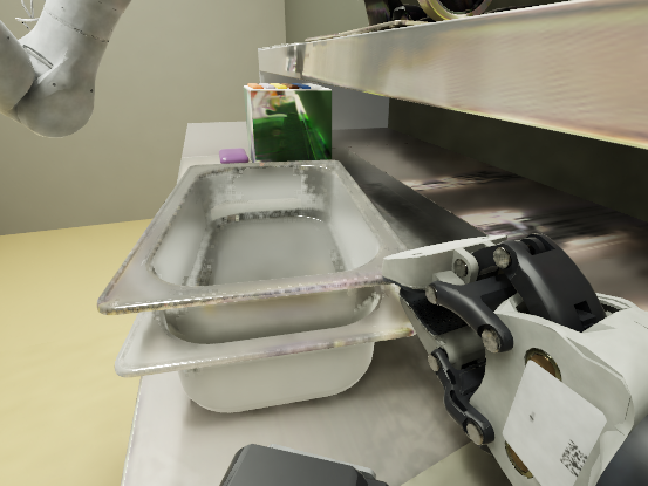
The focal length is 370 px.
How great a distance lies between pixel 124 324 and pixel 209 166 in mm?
1632

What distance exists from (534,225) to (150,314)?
19.47 inches

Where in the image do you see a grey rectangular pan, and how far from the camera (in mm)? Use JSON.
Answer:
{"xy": [338, 358], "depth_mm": 237}

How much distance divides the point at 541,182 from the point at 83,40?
804 millimetres

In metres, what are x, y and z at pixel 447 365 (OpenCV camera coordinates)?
(0.055, 0.053, 0.165)

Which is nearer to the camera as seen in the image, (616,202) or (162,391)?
(162,391)

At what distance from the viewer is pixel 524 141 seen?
0.701m

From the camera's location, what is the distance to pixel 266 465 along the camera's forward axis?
0.092m

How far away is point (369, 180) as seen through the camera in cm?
70.0

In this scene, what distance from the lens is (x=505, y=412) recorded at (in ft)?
0.437

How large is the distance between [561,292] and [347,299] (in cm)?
12.5

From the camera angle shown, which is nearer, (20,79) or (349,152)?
(20,79)

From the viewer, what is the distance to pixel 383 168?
78.3 cm

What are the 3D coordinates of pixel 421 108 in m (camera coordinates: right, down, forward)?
(0.292, -0.403, 1.037)

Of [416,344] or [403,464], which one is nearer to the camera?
[403,464]

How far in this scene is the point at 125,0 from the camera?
1.706ft

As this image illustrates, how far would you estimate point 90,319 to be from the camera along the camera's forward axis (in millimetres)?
1827

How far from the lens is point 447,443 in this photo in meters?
0.231
